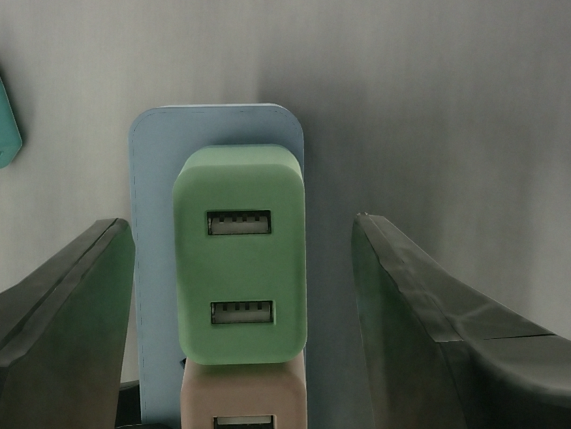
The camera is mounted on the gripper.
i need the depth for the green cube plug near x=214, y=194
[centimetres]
I'd say 14.5 cm.

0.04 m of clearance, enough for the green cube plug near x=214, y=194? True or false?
True.

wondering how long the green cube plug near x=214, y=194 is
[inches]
Best guess, 1.9 in.

